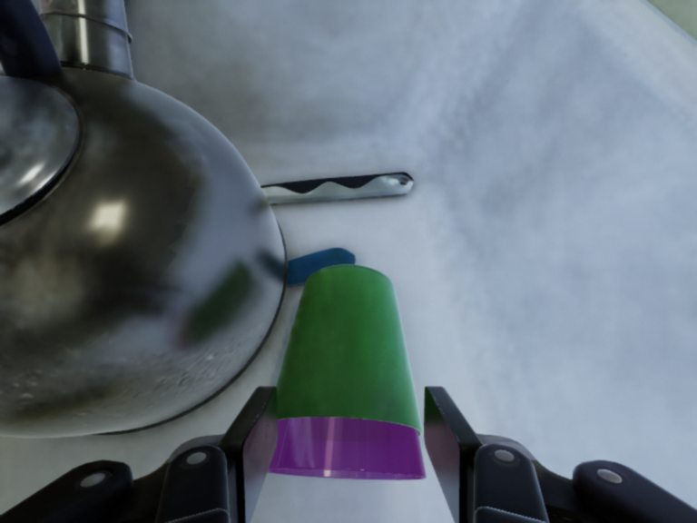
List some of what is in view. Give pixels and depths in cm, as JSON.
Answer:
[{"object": "purple cup", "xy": [349, 453], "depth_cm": 12.5}, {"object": "utensil", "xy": [368, 185], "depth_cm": 27.6}]

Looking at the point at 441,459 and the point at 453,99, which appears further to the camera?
the point at 453,99

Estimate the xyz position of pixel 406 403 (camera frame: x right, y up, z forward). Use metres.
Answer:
(0.026, -0.063, 0.146)

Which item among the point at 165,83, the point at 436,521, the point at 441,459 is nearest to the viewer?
the point at 441,459

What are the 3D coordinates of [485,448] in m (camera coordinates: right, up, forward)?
(0.031, -0.042, 0.074)

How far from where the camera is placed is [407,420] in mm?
141

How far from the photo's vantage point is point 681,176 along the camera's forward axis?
0.12 meters

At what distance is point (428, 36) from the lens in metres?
0.22

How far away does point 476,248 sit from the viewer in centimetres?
23.2

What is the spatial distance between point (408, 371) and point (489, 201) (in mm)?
126

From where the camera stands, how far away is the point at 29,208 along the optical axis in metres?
0.11

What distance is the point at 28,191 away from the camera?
10.7cm

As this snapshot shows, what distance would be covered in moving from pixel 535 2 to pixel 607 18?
0.05 m

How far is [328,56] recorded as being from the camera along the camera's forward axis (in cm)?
22.7

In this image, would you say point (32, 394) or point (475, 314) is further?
point (475, 314)

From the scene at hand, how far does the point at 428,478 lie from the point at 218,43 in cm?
29.5

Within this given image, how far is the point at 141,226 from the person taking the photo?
0.12 meters
